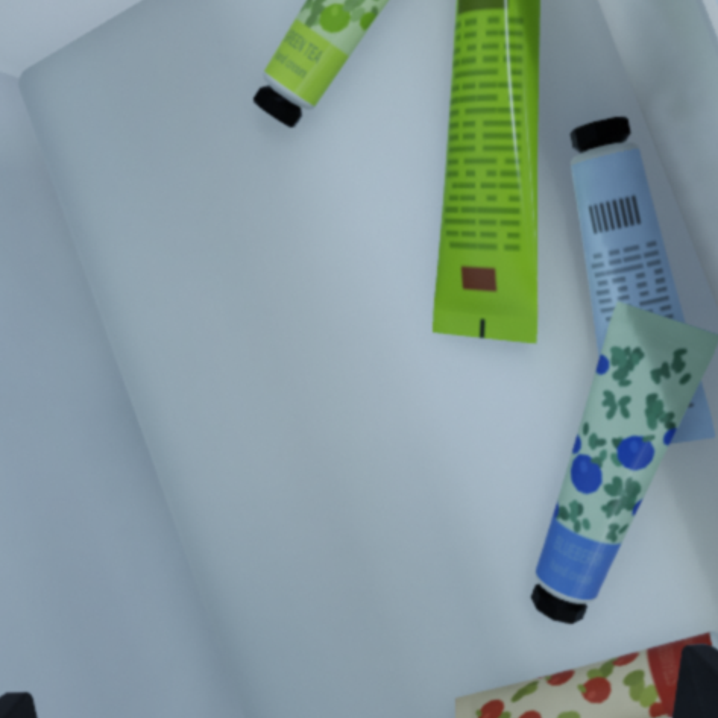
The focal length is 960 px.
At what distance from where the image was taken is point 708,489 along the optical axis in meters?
0.346

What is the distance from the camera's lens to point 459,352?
0.375m

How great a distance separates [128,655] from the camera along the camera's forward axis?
0.383 meters

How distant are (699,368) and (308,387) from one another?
15.4cm

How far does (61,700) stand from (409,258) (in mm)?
210

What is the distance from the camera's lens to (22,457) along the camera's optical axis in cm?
37.3

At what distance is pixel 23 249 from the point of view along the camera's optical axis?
40.8 centimetres

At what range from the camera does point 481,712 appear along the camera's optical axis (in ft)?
1.217

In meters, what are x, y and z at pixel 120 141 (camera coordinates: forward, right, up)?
(0.420, -0.104, 0.095)

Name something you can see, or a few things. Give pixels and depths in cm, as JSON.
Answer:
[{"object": "small pale green tube", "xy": [321, 49], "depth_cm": 36.2}, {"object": "large bright green tube", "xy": [489, 59], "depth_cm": 33.5}, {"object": "small light blue tube", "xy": [630, 261], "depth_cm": 32.9}]

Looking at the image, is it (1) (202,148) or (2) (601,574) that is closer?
(2) (601,574)

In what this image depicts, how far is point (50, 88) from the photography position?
430mm

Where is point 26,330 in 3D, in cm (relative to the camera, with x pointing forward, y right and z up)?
(39.5, -13.6, 1.2)

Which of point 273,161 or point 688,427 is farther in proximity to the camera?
point 273,161

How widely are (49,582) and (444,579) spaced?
0.501ft

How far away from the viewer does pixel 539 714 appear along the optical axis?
0.352m

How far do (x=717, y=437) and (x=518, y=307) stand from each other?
85mm

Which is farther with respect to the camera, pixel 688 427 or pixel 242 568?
pixel 242 568
